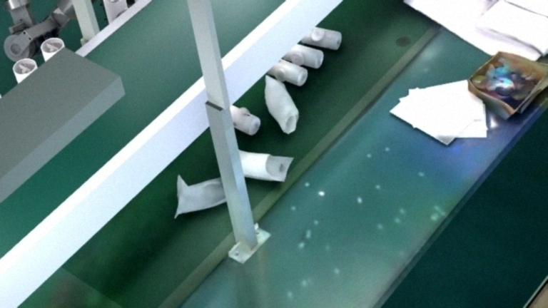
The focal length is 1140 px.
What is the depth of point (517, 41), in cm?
274.9
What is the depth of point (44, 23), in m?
2.630
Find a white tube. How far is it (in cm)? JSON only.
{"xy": [334, 38], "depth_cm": 280.0}
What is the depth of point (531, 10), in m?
2.799
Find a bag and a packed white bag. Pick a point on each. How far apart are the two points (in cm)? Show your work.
Bag: pixel (276, 171), depth ≈ 253.3 cm
Packed white bag: pixel (273, 95), depth ≈ 265.5 cm
Difference across the image ≈ 17.5 cm
Depth difference = 265.5 - 253.3 = 12.2 cm
Distance = √(difference across the image² + depth difference²) = √(17.5² + 12.2²) = 21.3 cm
